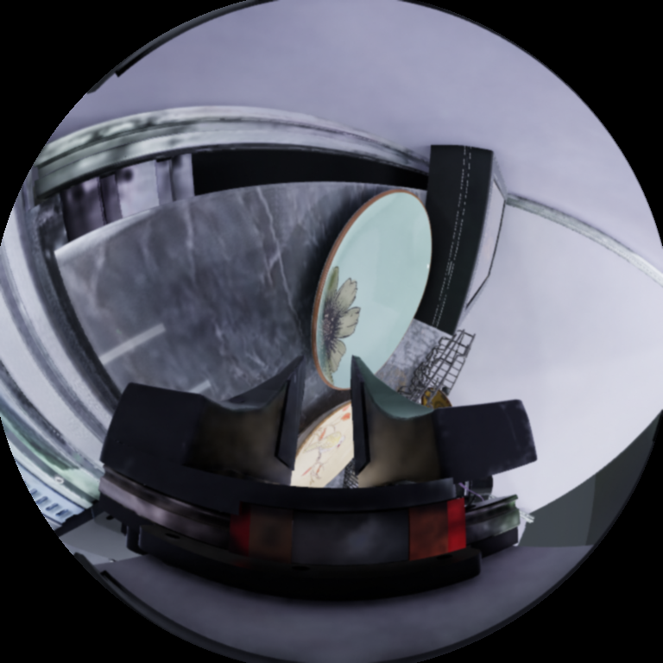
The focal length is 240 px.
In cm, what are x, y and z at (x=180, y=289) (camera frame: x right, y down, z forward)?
(-7.5, -2.1, 9.9)

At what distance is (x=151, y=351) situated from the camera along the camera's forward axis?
9.8cm

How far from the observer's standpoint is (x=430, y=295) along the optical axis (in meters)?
0.298

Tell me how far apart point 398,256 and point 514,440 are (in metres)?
0.229

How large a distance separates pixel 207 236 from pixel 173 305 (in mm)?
38

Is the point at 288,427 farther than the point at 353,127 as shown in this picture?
No

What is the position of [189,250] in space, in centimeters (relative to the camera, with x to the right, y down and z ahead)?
(-6.8, -3.9, 9.5)

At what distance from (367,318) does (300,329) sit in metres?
0.082

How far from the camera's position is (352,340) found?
23.1cm

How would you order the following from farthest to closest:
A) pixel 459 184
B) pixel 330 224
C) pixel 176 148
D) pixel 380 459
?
1. pixel 459 184
2. pixel 330 224
3. pixel 176 148
4. pixel 380 459

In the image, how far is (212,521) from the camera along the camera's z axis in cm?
2.5

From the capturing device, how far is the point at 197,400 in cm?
3.3

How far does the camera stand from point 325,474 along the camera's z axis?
1.106 ft

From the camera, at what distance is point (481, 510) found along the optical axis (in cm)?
2.5

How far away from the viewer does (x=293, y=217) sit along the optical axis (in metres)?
0.131

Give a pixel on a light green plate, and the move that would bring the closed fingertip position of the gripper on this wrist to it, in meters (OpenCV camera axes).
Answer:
(375,304), offset (0.047, -0.041, 0.094)

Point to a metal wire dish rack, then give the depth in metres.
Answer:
[445, 389], 0.719 metres

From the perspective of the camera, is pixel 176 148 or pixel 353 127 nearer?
pixel 176 148

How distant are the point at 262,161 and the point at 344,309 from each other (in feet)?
0.480
